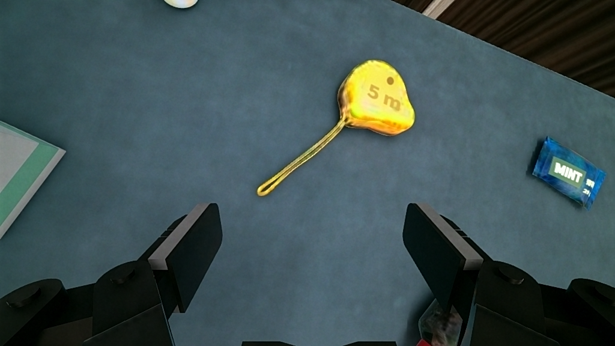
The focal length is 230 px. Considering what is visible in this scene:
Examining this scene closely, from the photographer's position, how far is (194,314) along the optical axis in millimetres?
199

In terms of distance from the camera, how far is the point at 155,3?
22.6cm

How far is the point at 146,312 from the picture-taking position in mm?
46

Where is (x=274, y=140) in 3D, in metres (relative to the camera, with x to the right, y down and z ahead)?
(-0.033, -0.033, 0.236)

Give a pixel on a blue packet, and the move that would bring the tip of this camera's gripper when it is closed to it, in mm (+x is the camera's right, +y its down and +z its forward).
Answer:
(584,188), offset (365, 1, 196)

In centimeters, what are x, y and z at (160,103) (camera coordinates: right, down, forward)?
(-13.7, -6.5, 21.5)

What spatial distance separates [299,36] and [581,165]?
1.329 ft

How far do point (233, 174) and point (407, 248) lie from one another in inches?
6.63

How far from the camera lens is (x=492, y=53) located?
0.33 meters

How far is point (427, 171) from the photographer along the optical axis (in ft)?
0.90

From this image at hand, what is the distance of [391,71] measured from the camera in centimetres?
24.6

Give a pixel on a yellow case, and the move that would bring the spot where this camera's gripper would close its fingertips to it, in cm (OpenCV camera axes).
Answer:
[371,95], offset (6.3, -9.8, 12.5)

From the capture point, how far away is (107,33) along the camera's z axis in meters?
0.21

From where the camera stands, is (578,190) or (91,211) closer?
(91,211)

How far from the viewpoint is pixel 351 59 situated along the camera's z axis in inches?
10.65

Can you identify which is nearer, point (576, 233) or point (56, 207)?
point (56, 207)

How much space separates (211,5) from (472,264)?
30.1cm

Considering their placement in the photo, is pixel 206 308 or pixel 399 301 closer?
pixel 206 308

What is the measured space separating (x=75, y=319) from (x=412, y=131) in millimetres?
298
